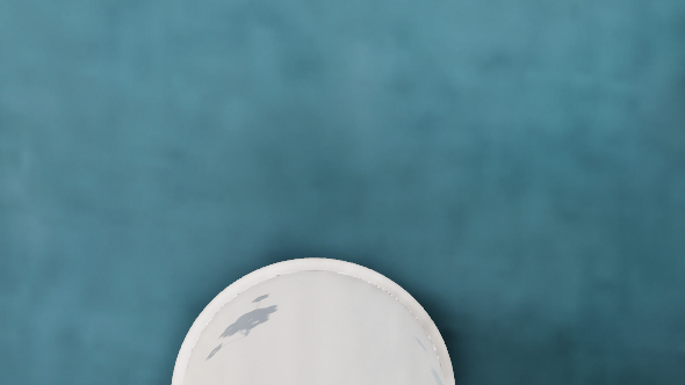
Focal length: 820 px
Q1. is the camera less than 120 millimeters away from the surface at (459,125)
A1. no

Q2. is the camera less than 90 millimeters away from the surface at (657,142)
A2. no

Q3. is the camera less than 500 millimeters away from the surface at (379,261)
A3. yes

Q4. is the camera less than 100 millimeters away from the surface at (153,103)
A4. no

